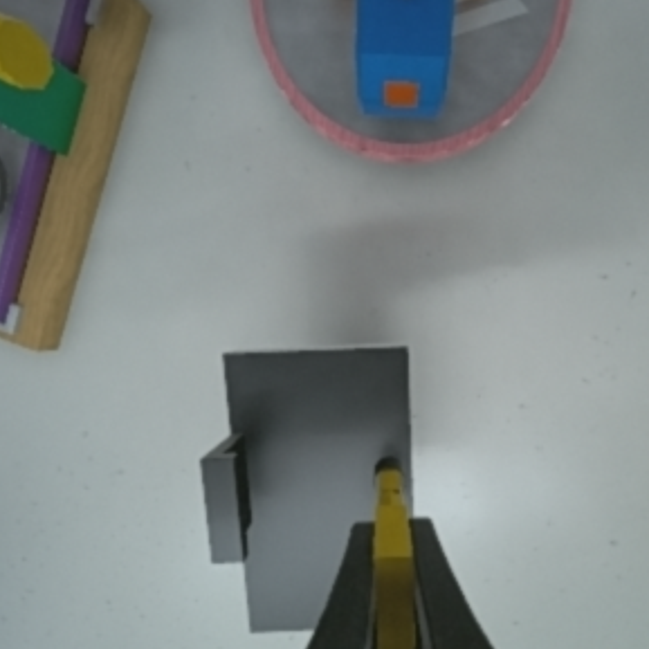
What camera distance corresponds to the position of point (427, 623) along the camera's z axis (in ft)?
0.164

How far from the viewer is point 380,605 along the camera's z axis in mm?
67

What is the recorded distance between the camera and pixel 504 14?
0.578 feet

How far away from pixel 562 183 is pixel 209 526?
0.243 m

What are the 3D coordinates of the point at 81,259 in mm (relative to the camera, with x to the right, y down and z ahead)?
(-136, -34, 252)

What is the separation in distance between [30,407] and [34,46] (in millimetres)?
206

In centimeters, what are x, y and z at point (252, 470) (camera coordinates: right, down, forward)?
(-2.4, 6.0, 14.0)

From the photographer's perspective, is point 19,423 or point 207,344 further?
point 19,423

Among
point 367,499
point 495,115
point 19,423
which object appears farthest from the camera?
point 19,423

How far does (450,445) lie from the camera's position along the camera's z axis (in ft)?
0.667

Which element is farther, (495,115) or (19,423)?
(19,423)

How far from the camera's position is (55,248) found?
0.790 ft

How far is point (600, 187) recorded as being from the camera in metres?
0.185

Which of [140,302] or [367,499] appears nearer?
[367,499]

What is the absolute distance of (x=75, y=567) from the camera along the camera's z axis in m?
0.259

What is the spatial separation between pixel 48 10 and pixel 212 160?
3.79 inches

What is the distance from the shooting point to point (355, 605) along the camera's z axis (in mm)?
57

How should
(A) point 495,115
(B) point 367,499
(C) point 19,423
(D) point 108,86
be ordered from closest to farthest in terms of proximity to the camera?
(B) point 367,499, (A) point 495,115, (D) point 108,86, (C) point 19,423

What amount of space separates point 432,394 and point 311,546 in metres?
0.112

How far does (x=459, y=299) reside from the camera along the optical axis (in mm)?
203

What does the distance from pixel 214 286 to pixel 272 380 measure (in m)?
0.116

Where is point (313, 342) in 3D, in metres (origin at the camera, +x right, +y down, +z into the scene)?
(0.001, 0.015, 0.223)

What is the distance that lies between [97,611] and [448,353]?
11.63 inches
